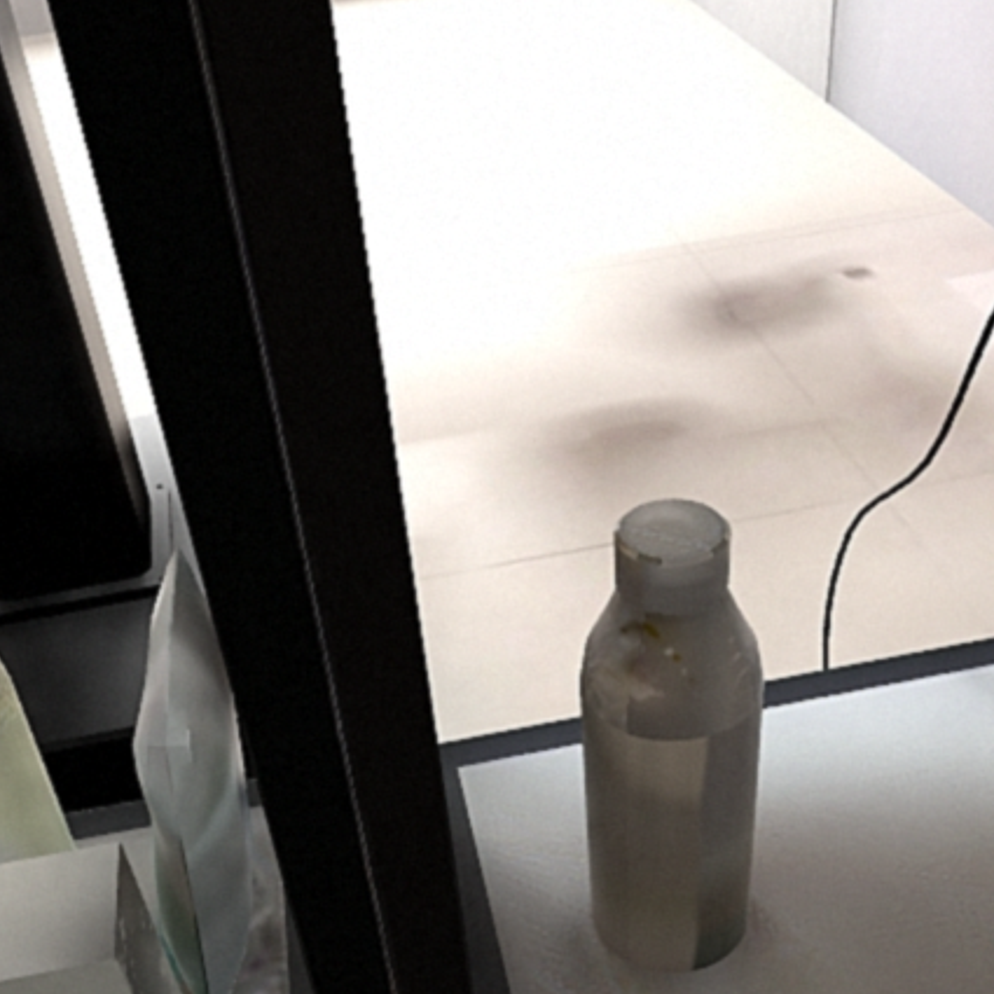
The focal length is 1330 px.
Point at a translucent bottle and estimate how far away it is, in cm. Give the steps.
Pixel: (700, 787)
Edges: (582, 735), (759, 735)
Apparent size = 759 - 582 = 177 px
True size ~ 7.9 cm
Depth = focal length * true size / apparent size = 1330 * 7.9 / 177 = 59.4 cm
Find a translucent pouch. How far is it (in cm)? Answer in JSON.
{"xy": [216, 812], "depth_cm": 61.5}
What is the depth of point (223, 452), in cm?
33.7
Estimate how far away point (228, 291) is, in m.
0.311
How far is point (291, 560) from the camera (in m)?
0.360
